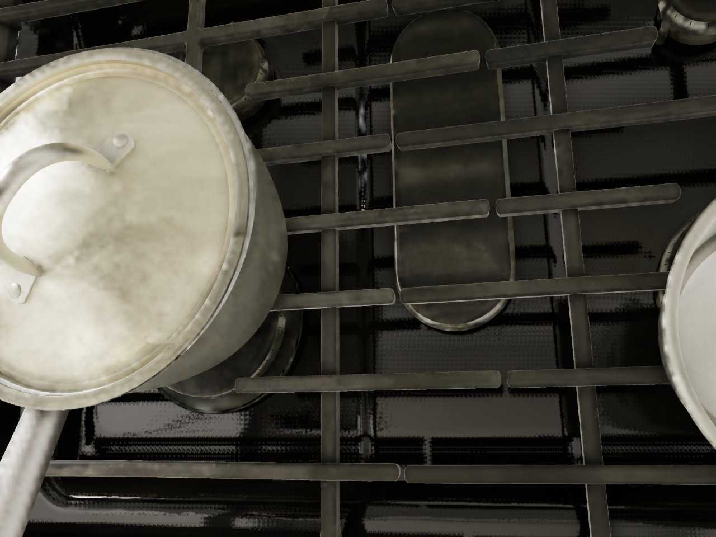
Of the metal cookware near (142, 175) and the grate near (367, 76), the one nearer the lens is the metal cookware.
Seen from the camera, the pot near (262, 260) lies at a depth of 325 millimetres.
The depth at pixel (535, 310) is 408 millimetres.
